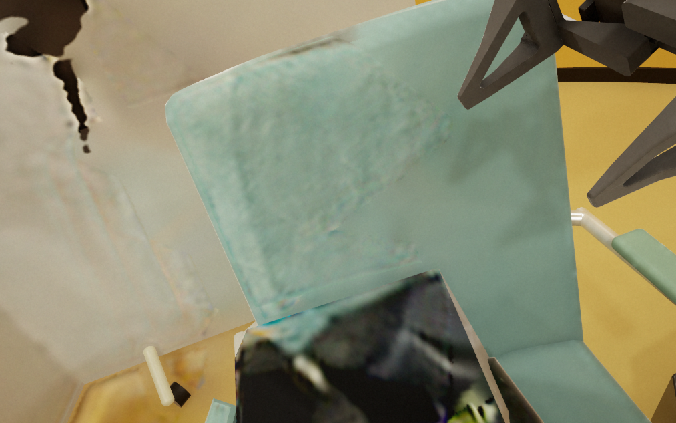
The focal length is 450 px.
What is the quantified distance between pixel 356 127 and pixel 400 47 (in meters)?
0.11

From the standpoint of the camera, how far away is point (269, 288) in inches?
23.82

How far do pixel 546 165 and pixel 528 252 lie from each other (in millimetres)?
136

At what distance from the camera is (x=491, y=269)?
0.68 m

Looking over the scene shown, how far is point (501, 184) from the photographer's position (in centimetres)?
63.0

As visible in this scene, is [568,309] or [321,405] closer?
[321,405]

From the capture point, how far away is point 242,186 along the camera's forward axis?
55.4cm

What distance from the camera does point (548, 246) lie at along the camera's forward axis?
66.8 centimetres

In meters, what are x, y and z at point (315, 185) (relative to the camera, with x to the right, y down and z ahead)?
(-0.029, -0.034, 0.585)

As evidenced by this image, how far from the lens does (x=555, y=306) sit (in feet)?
2.33

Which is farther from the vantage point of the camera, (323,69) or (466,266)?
(466,266)

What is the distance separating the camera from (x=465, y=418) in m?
0.45

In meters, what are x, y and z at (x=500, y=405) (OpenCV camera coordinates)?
(0.173, 0.206, 0.483)

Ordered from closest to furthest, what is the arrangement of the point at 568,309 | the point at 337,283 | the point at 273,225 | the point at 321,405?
the point at 321,405 → the point at 273,225 → the point at 337,283 → the point at 568,309

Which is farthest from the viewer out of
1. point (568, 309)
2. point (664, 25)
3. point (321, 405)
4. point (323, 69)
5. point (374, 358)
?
point (568, 309)

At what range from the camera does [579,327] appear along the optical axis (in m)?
0.73

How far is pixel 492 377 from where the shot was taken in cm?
53.8

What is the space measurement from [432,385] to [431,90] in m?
0.35

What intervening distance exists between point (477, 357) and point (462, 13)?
0.40 meters

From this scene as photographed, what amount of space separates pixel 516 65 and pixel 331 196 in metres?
0.34

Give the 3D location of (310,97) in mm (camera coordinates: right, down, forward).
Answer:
(-33, -137, 546)

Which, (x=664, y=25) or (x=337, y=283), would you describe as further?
(x=337, y=283)

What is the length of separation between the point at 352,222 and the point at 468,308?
242 mm
